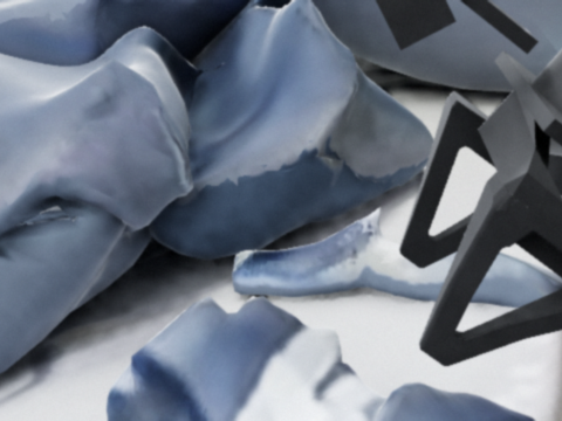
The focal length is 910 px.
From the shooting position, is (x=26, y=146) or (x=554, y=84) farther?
(x=26, y=146)

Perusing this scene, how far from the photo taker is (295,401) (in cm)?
38.9

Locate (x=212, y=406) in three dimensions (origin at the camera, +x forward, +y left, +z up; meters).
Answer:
(0.387, 0.029, -0.083)

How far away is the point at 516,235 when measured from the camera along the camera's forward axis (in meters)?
0.32

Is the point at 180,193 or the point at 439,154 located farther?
the point at 180,193

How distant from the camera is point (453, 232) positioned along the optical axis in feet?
1.41

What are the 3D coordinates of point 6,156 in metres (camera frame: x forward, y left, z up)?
(0.518, 0.157, 0.031)

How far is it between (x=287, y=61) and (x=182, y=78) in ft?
0.31

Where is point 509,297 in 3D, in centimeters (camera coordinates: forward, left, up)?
(54.7, -13.6, -5.2)

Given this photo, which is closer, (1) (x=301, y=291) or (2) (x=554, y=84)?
(2) (x=554, y=84)

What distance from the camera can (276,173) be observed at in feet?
2.08

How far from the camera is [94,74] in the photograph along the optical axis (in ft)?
1.81

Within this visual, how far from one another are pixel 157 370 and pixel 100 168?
17.0cm

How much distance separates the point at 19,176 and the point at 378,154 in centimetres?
30.1

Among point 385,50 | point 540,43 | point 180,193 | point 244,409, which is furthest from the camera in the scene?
point 385,50

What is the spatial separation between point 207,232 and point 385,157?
0.581 feet

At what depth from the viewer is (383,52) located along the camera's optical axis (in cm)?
102.3

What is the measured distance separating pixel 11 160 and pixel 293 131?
0.21 meters

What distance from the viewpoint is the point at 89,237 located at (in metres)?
0.53

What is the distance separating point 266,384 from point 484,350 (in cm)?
9.5

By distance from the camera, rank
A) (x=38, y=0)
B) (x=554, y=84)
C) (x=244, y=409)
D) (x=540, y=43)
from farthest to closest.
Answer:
(x=540, y=43), (x=38, y=0), (x=244, y=409), (x=554, y=84)

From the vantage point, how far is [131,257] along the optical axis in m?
0.62

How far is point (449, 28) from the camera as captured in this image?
958 mm
